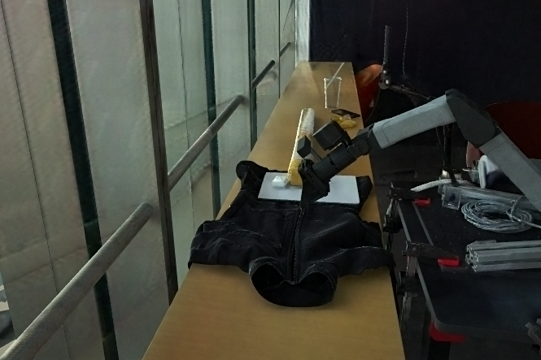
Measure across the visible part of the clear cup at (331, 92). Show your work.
True span: about 14.5 cm
Endpoints: (331, 108), (332, 82)
Apparent span = sqrt((332 - 331)^2 + (108 - 82)^2) = 26 px
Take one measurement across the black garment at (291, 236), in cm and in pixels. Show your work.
True span: about 46.8 cm
Endpoints: (201, 225), (383, 248)
Apparent span = sqrt((383 - 201)^2 + (248 - 225)^2) = 183 px
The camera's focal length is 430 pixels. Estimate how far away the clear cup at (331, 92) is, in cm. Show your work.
Distance = focal length * true span / apparent span = 430 * 14.5 / 26 = 239.8 cm
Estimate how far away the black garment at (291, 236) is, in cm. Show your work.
Distance = focal length * true span / apparent span = 430 * 46.8 / 183 = 110.0 cm
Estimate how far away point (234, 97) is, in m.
1.89
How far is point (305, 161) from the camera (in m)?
1.15
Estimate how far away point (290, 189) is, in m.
1.33
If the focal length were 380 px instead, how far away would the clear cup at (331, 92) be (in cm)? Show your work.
Distance = focal length * true span / apparent span = 380 * 14.5 / 26 = 211.9 cm
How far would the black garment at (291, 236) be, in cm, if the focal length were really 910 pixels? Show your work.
Distance = focal length * true span / apparent span = 910 * 46.8 / 183 = 232.7 cm
